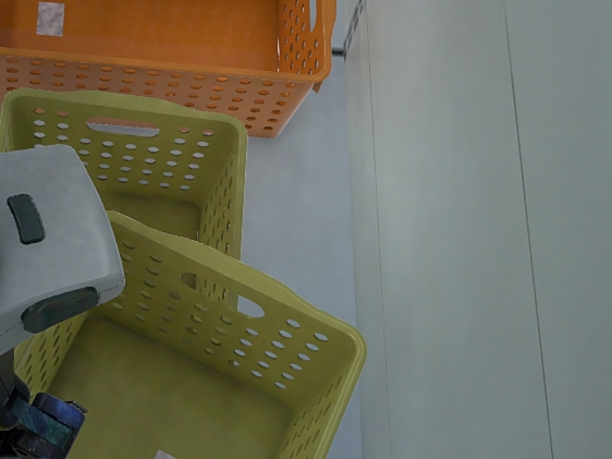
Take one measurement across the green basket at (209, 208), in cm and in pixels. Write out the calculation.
True size ≈ 17.1 cm
Edge pixels: (2, 101), (244, 191)
Apparent size = √((244 − 2)² + (191 − 101)²) = 258 px
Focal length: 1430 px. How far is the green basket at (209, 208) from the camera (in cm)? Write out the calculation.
Depth = focal length × true size / apparent size = 1430 × 17.1 / 258 = 94.8 cm
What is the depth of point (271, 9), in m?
1.147
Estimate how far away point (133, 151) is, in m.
1.001
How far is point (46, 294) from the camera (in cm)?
52.4
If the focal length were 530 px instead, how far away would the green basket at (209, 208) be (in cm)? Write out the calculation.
Depth = focal length × true size / apparent size = 530 × 17.1 / 258 = 35.1 cm
